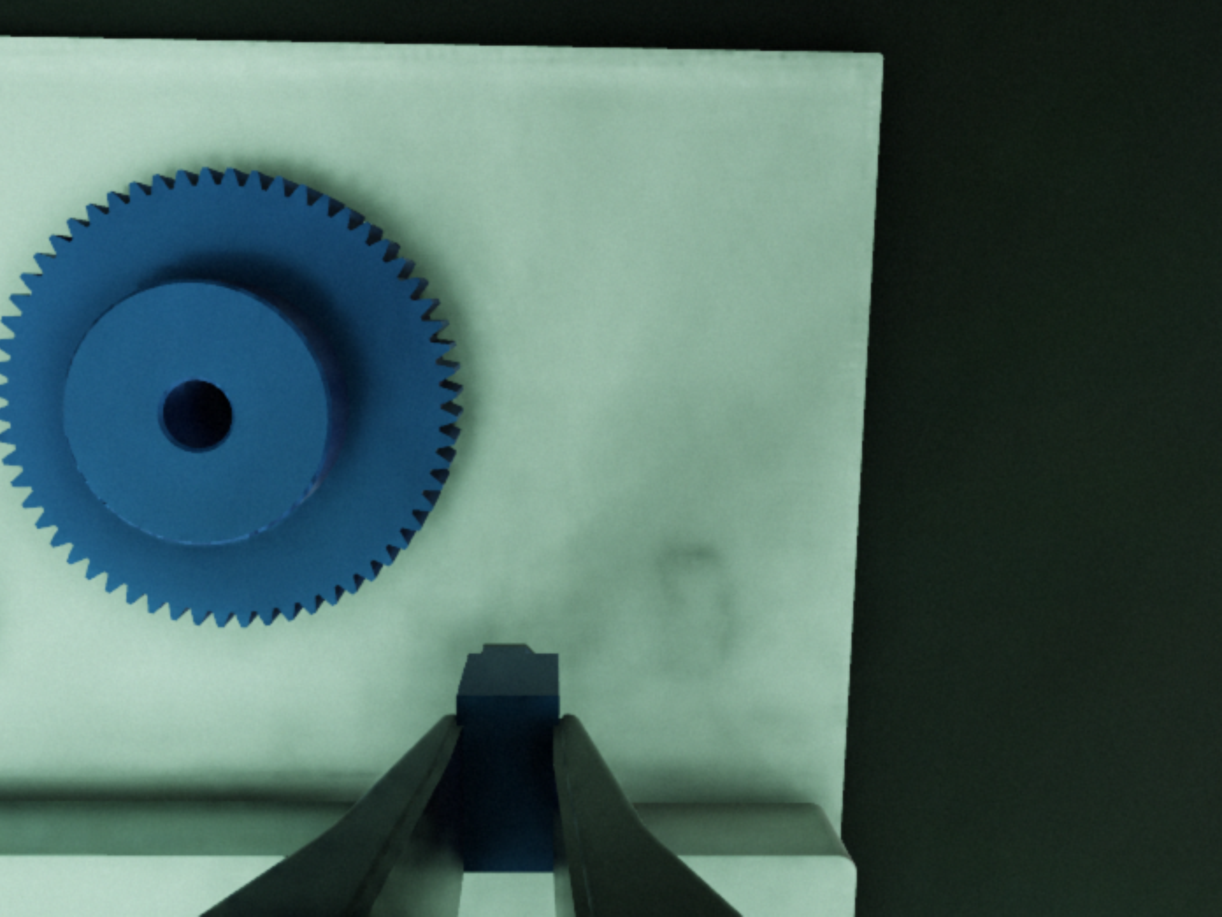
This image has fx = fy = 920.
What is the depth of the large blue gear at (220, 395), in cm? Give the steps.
True size: about 6.2 cm
Opposite edges: (16, 293), (435, 503)
Apparent size = sqrt((435 - 16)^2 + (503 - 293)^2) = 469 px
Depth = focal length * true size / apparent size = 920 * 6.2 / 469 = 12.2 cm
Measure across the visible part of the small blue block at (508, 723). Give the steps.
True size: about 3.0 cm
Opposite edges: (508, 642), (508, 873)
Apparent size = 873 - 642 = 231 px
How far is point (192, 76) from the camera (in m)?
0.128
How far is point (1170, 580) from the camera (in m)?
0.146
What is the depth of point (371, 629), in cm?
13.8
